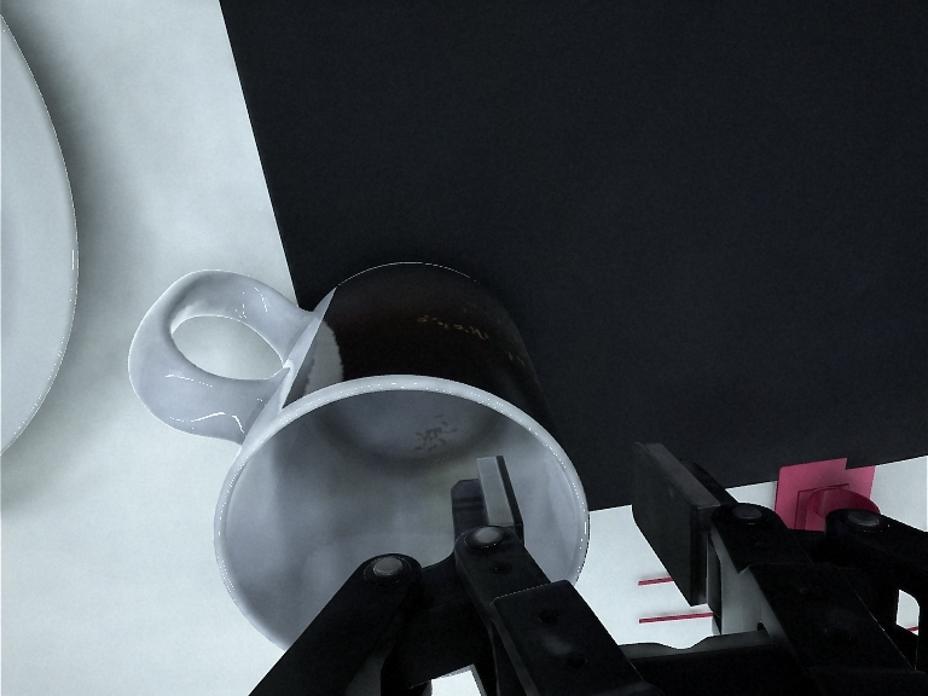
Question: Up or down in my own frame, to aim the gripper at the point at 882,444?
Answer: down

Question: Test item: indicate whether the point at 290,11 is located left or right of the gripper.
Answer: left

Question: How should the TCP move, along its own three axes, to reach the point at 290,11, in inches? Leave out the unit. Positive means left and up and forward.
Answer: (3.0, 5.0, 2.6)

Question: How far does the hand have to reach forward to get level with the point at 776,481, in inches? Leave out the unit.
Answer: 4.1

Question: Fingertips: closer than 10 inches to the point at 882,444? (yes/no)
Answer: yes

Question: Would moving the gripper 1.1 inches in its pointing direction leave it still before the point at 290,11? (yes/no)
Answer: yes

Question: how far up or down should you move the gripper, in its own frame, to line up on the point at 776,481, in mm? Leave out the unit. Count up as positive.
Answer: -50

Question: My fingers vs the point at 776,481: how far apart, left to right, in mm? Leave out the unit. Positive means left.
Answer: -117

